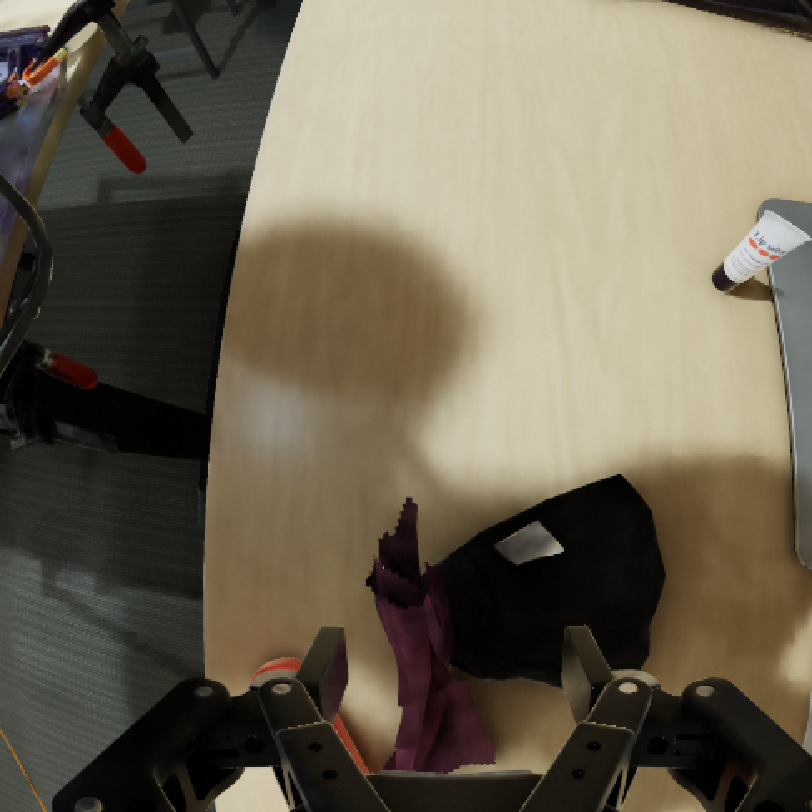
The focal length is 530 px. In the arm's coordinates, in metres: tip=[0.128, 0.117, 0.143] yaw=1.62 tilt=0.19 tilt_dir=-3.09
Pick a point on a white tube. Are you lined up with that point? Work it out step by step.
White tube: pixel (764, 248)
Going straight down, the gripper lands at: (454, 602)
Offset right in the image ≈ 0.166 m
Offset up in the image ≈ 0.170 m
Image right, in the arm's axes = (cos(yaw), sin(yaw)) = (cos(1.62), sin(1.62)) = (-0.049, 0.999)
Image up, in the arm's axes = (-sin(yaw), cos(yaw)) = (-0.999, -0.049)
Move = offset right * image right + offset up * image up = 0.166 * (-0.049, 0.999) + 0.170 * (-0.999, -0.049) = (-0.178, 0.158) m
Target = tip + move = (0.128, 0.117) + (-0.178, 0.158) = (-0.050, 0.275) m
Distance to move = sqrt((-0.178)^2 + 0.158^2) = 0.238 m
Lined up (within 0.02 m)? 0.238 >= 0.02, so no
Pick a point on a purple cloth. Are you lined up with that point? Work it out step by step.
Purple cloth: pixel (451, 714)
Going straight down, the gripper lands at: (454, 602)
Offset right in the image ≈ -0.001 m
Offset up in the image ≈ -0.061 m
Image right, in the arm's axes = (cos(yaw), sin(yaw)) = (cos(1.62), sin(1.62)) = (-0.049, 0.999)
Image up, in the arm's axes = (-sin(yaw), cos(yaw)) = (-0.999, -0.049)
Move = offset right * image right + offset up * image up = -0.001 * (-0.049, 0.999) + (-0.061) * (-0.999, -0.049) = (0.061, 0.002) m
Target = tip + move = (0.128, 0.117) + (0.061, 0.002) = (0.189, 0.119) m
Distance to move = sqrt(0.061^2 + 0.002^2) = 0.061 m
Lined up (within 0.02 m)? 0.061 >= 0.02, so no
